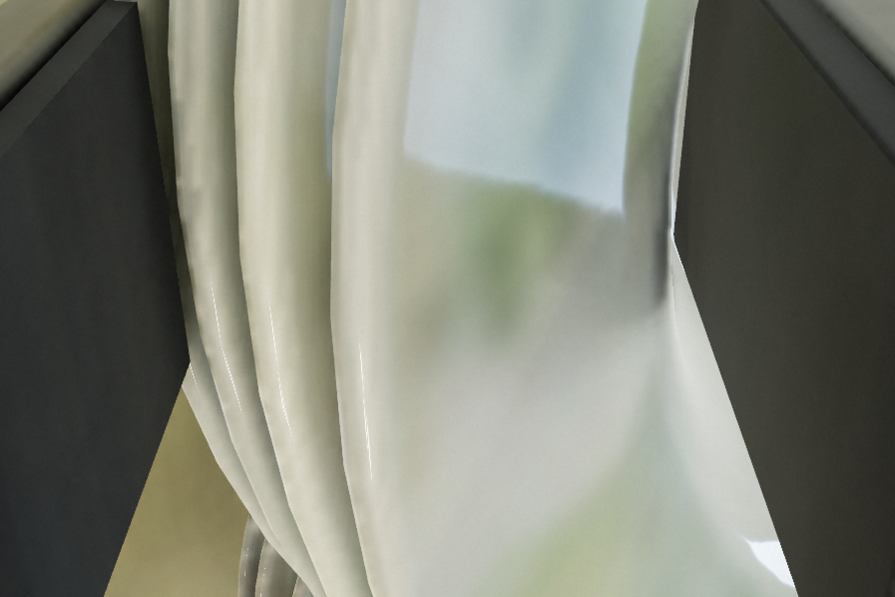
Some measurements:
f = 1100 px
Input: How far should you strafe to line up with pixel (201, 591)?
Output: 8.4 cm to the left
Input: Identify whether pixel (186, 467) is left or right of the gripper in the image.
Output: left
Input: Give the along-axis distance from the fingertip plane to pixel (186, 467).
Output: around 17.3 cm
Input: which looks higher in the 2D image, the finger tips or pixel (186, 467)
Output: the finger tips
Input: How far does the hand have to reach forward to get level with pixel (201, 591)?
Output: around 17.3 cm
